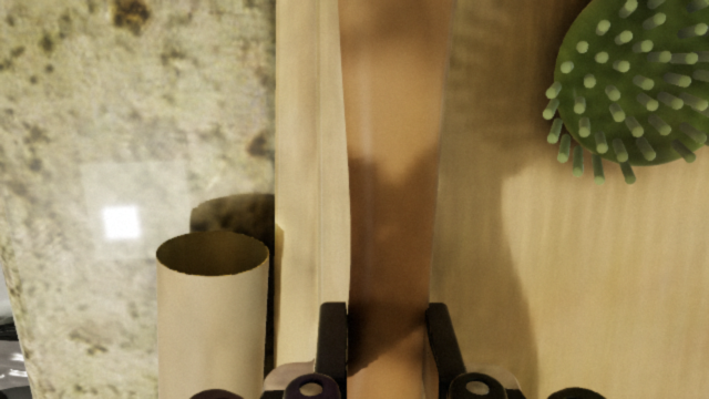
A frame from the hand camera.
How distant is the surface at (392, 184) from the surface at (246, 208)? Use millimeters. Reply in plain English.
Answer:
The surface at (392, 184) lies at a distance from the surface at (246, 208) of about 143 mm.
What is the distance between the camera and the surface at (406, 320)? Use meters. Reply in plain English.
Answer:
The surface at (406, 320) sits 0.160 m from the camera.
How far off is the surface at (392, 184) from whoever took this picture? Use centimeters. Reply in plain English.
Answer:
From the lens, the surface at (392, 184) is about 14.8 cm away.
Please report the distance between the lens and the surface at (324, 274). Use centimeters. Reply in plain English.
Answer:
The distance between the lens and the surface at (324, 274) is 25.2 cm.
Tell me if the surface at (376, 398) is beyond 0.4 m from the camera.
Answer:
No.
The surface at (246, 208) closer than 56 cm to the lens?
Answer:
Yes.
